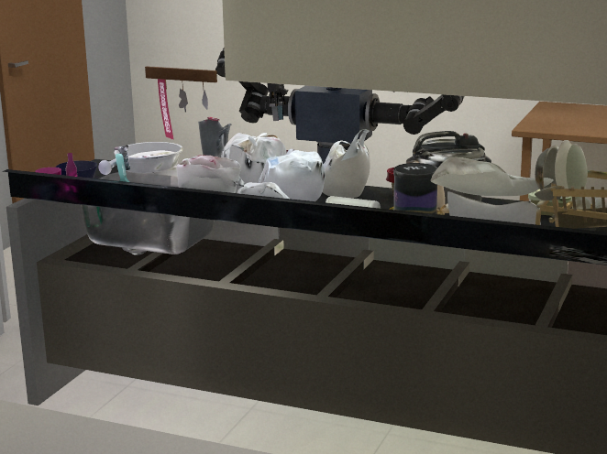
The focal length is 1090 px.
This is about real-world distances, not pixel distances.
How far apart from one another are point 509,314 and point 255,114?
1.78 meters

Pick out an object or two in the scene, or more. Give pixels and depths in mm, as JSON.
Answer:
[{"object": "open white bag", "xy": [337, 167], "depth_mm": 3996}, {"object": "plate", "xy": [572, 171], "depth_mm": 3395}]

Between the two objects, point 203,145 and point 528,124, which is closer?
point 203,145

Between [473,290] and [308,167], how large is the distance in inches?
29.36

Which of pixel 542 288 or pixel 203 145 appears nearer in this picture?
pixel 542 288

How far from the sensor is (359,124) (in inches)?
189.39

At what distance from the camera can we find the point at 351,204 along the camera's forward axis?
3.77 meters

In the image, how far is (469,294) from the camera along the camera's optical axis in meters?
3.90

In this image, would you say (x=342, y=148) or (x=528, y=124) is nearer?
(x=342, y=148)

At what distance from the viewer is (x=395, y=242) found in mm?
4193

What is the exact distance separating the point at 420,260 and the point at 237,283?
705 millimetres

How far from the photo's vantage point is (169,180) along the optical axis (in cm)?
438.7

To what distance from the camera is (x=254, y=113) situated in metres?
5.00

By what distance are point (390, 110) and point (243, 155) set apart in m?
0.97

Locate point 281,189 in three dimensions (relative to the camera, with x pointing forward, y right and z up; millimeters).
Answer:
(3912, -81, 134)

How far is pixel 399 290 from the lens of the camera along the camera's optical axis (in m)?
3.94

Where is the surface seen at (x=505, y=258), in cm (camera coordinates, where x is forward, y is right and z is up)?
(404.1, 75.2, -11.8)

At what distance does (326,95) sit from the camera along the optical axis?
482.2 centimetres
